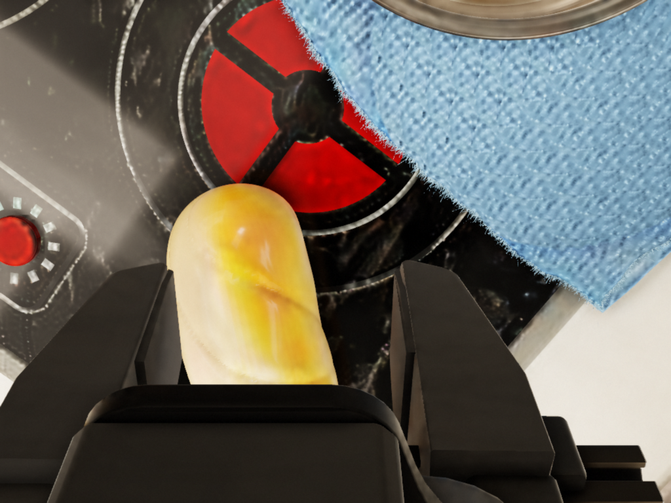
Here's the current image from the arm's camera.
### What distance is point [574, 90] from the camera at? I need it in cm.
17.8 centimetres

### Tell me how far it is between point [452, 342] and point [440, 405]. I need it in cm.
1.4 centimetres

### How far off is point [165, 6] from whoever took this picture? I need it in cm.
18.3 centimetres

